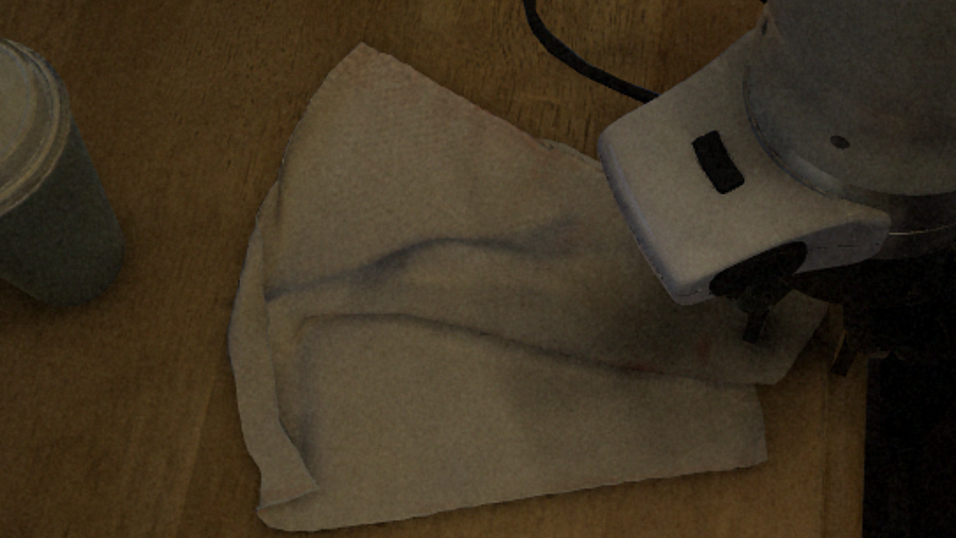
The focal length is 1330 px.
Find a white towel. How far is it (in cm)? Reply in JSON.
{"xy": [371, 302], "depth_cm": 64.1}
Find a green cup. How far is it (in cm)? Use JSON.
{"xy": [80, 239], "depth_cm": 61.2}
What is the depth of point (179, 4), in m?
0.744
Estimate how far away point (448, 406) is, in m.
0.617
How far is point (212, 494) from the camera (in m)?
0.616
